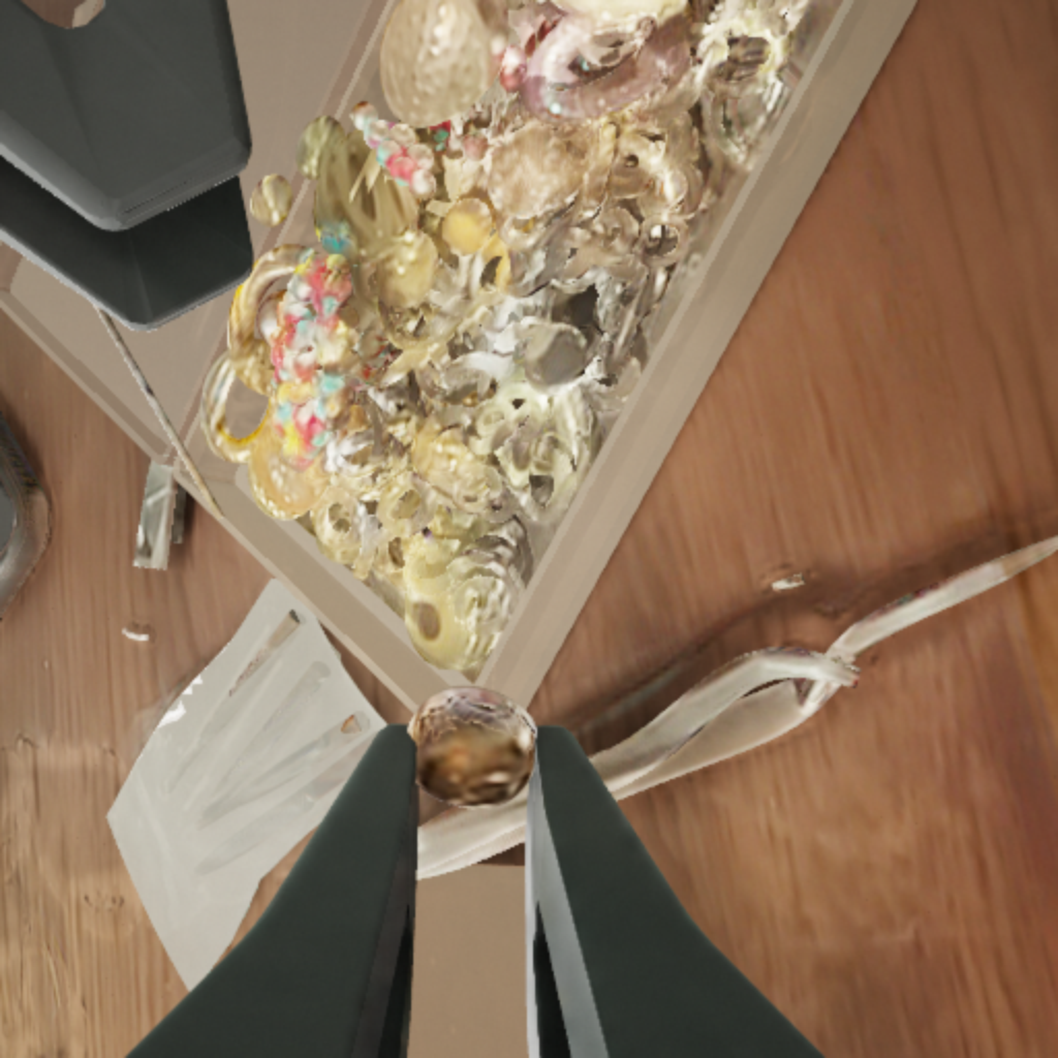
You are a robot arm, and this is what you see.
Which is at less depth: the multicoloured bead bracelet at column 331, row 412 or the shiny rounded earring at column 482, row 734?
shiny rounded earring
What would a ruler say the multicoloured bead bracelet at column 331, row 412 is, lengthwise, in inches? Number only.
1.4
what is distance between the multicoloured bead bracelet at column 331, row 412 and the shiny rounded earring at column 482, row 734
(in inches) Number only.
4.4
